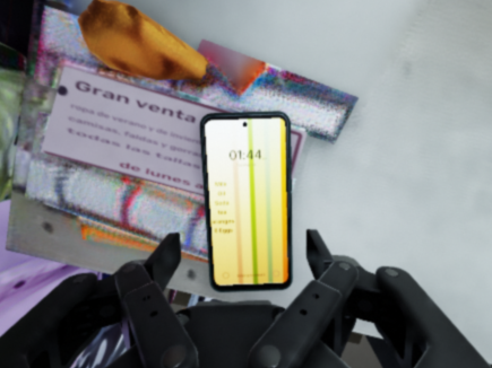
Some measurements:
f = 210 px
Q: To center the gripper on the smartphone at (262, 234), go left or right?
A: right
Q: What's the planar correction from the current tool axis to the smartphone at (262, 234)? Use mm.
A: It's 15 millimetres to the right and 18 millimetres down.
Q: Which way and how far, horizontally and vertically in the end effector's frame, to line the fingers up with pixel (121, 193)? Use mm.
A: The in-plane displacement from the gripper axis to pixel (121, 193) amounts to 120 millimetres to the left and 18 millimetres up.
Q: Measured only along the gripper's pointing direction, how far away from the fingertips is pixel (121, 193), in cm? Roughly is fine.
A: Pixel (121, 193) is 5 centimetres ahead.
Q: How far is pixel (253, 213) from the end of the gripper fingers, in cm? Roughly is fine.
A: 4 centimetres away.
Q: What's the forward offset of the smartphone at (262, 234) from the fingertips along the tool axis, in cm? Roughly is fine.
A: About 4 centimetres along the axis.
